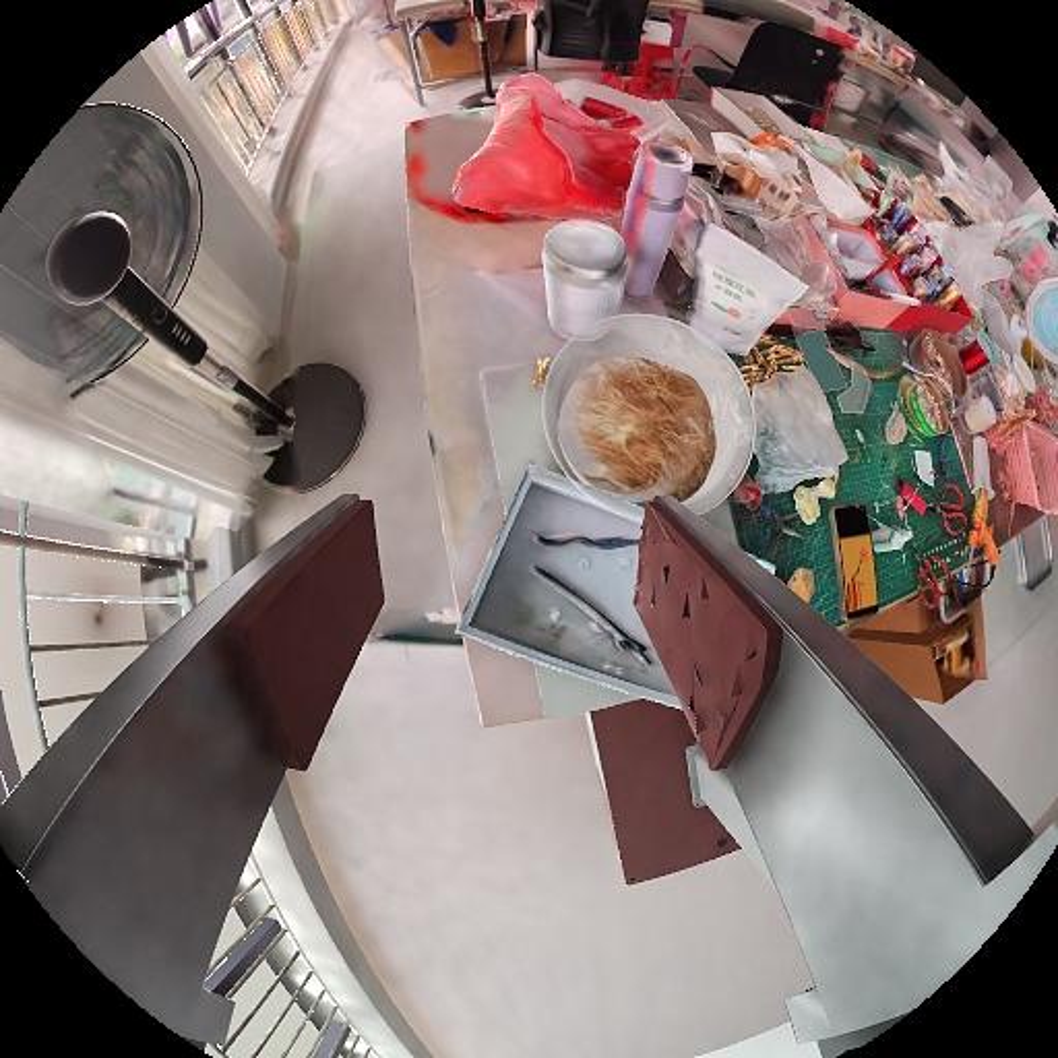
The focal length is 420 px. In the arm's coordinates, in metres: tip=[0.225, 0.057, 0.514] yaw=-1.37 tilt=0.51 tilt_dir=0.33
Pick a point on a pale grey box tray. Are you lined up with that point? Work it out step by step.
Pale grey box tray: pixel (563, 639)
Spot straight below the gripper: (534, 584)
Gap right in the image ≈ 0.033 m
Gap up in the image ≈ -0.064 m
Image right, in the arm's axes = (cos(yaw), sin(yaw)) = (cos(-1.37), sin(-1.37)) = (0.199, -0.980)
Image up, in the arm's axes = (-sin(yaw), cos(yaw)) = (0.980, 0.199)
Move = gap right * image right + gap up * image up = 0.033 * (0.199, -0.980) + (-0.064) * (0.980, 0.199) = (-0.056, -0.045) m
Goal = tip + move = (0.225, 0.057) + (-0.056, -0.045) = (0.169, 0.012) m
Length of the move = sqrt((-0.056)^2 + (-0.045)^2) = 0.072 m
Lined up (within 0.02 m)? 0.072 >= 0.02, so no
